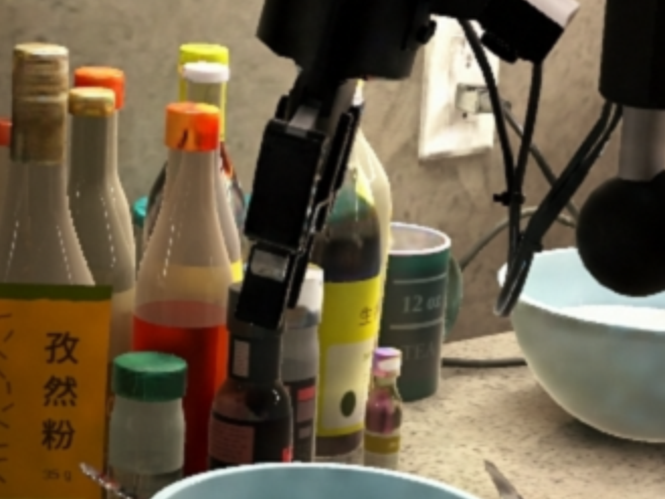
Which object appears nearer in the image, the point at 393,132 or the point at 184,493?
the point at 184,493

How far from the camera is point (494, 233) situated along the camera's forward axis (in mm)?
1766

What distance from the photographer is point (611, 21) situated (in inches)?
22.27

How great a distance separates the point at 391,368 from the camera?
4.993ft

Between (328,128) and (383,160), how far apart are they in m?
0.648

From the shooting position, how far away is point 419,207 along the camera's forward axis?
5.879ft

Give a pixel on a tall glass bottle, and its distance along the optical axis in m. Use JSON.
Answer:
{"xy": [43, 213], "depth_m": 1.321}

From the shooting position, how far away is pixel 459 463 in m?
1.574

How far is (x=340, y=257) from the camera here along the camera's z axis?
1.528m

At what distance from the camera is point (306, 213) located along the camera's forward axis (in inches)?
43.16

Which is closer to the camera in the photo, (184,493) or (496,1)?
(496,1)

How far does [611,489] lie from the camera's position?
1541 mm

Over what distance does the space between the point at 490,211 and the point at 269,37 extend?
2.425 ft

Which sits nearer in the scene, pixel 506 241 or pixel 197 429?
pixel 197 429

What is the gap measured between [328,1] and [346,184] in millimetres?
436

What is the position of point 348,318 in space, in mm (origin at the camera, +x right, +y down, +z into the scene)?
(10, 43, 1541)

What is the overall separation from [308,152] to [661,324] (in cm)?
71.1

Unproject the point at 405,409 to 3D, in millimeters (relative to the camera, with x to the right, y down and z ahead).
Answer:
(50, 109, 1679)
